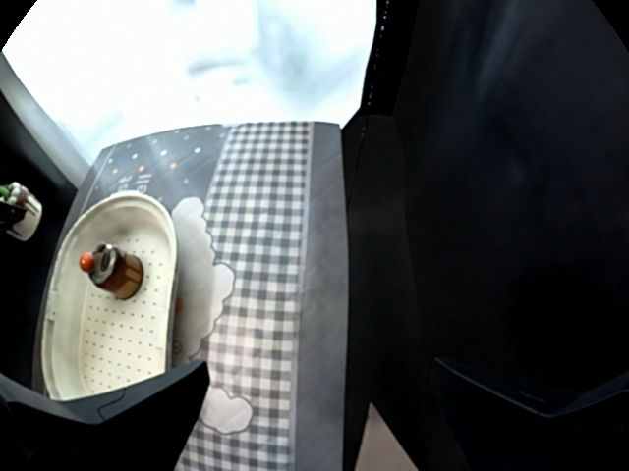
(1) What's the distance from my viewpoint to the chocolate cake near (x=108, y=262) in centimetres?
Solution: approx. 20.4 cm
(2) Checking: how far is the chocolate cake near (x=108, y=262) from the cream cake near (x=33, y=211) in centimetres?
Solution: approx. 15.2 cm
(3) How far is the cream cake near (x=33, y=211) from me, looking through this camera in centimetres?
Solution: approx. 17.2 cm
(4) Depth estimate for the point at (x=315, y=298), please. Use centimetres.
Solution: approx. 25.8 cm
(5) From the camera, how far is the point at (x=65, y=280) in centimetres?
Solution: approx. 21.4 cm
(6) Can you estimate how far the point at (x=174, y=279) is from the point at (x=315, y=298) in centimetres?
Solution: approx. 14.6 cm
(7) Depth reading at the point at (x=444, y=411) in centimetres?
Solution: approx. 6.4 cm
